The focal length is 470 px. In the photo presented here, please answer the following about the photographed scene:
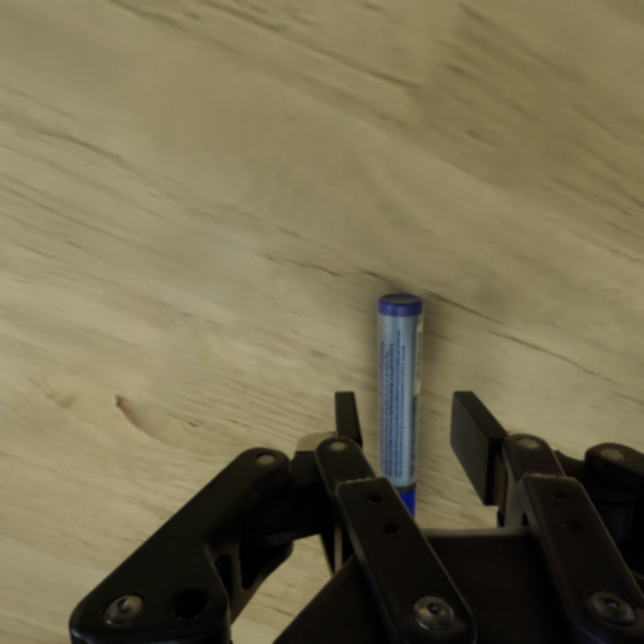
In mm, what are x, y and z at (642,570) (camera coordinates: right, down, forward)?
(74, 57, 109)

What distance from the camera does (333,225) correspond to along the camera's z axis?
19.7 centimetres

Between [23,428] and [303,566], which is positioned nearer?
[23,428]

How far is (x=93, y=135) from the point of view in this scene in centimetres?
18.6

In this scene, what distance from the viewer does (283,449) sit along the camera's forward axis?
0.745 ft

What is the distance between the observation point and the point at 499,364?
21.5cm

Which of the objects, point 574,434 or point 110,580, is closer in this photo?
point 110,580

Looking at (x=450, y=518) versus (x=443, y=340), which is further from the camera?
(x=450, y=518)

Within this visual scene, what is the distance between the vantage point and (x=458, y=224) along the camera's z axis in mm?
197

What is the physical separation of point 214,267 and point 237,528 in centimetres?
12.6

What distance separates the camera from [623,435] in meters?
0.226

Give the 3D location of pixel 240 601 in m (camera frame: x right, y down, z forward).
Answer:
(-0.018, 0.061, 0.103)

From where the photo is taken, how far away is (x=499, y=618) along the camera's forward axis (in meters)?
0.073

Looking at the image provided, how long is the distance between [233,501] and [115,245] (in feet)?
0.457

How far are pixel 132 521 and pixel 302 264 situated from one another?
0.158 meters

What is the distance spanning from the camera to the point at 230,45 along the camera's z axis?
178mm

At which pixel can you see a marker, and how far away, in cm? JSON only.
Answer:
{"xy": [403, 427], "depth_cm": 20.3}

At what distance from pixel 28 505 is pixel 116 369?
9.0 centimetres
